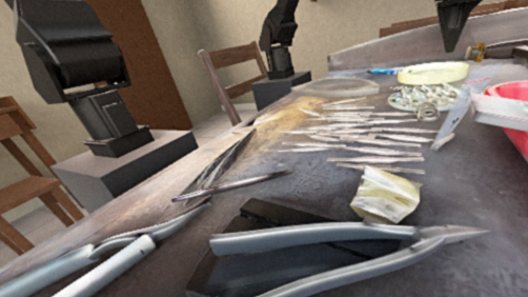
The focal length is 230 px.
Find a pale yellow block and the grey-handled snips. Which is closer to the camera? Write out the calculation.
Pale yellow block: at (381, 208), depth: about 12.5 cm
Grey-handled snips: at (284, 294), depth: about 8.5 cm
Compare the depths: 8.5 < 12.5
Closer to the camera: grey-handled snips
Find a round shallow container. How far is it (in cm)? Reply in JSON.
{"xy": [443, 70], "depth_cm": 42.8}
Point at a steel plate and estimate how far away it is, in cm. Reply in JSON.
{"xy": [507, 113], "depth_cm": 13.5}
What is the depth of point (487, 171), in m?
0.16
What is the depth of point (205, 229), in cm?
15.5
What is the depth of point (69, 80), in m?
0.26
